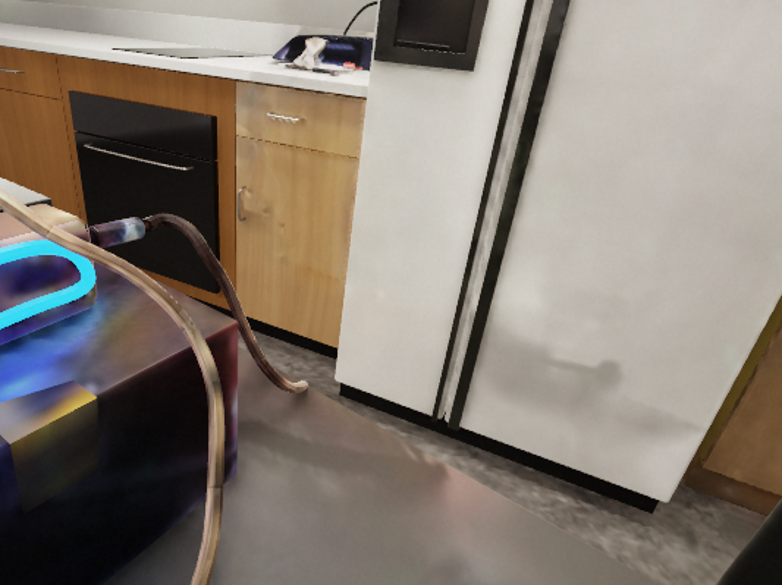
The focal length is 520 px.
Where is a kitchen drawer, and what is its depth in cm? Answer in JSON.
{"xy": [279, 106], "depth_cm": 141.0}
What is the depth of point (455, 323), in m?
1.237
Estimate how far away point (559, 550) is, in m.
0.244
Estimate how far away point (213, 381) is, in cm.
17.6
